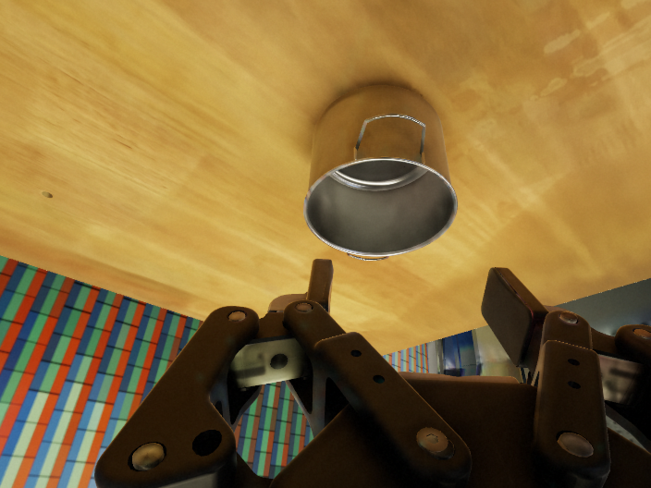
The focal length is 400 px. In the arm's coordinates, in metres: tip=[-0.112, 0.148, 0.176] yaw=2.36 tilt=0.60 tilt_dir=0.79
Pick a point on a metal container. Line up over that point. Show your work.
Metal container: pixel (386, 159)
Where the gripper would land: (392, 72)
Error right in the image ≈ -0.005 m
Error up in the image ≈ -0.005 m
Image right, in the arm's axes = (cos(yaw), sin(yaw)) = (cos(2.36), sin(2.36)) = (-0.710, 0.704)
Image up, in the arm's axes = (-sin(yaw), cos(yaw)) = (-0.704, -0.710)
Move = error right × image right + error up × image up = -0.005 × (-0.710, 0.704) + (-0.005) × (-0.704, -0.710) = (0.007, 0.000) m
Goal = tip + move = (-0.112, 0.148) + (0.007, 0.000) = (-0.105, 0.148) m
Distance to move = √(0.007² + 0.000²) = 0.007 m
Lined up to begin with (within 0.02 m)? 0.007 < 0.02, so yes
